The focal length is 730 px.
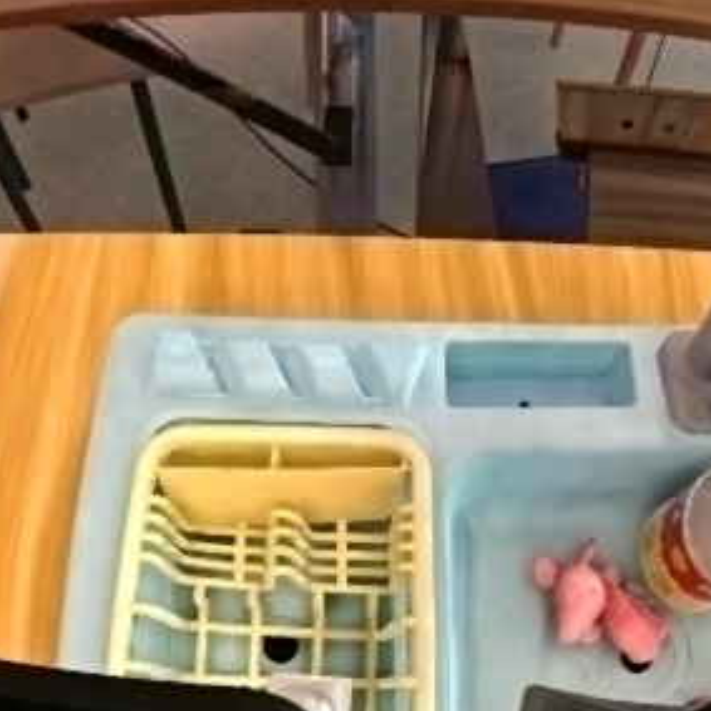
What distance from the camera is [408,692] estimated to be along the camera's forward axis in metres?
0.278

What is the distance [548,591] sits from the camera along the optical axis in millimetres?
345

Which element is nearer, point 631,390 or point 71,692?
point 71,692

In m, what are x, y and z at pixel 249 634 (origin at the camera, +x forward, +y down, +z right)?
(0.328, 0.133, -0.050)

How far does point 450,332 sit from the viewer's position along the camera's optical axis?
350mm

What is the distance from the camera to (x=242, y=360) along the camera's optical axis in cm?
31.8

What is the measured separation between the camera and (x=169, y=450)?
31.8 cm

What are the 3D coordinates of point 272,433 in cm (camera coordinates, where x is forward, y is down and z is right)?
(31.7, 3.4, -3.6)

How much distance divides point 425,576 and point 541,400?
12.9cm

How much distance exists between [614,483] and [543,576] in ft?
0.192

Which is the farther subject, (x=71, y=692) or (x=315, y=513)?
(x=315, y=513)

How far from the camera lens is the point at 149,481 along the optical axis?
0.307m

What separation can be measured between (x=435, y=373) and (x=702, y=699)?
21.0cm

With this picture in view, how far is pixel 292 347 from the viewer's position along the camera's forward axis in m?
0.327

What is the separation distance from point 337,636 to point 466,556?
0.246 feet

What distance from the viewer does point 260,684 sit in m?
0.315

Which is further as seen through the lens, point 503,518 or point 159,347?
point 503,518
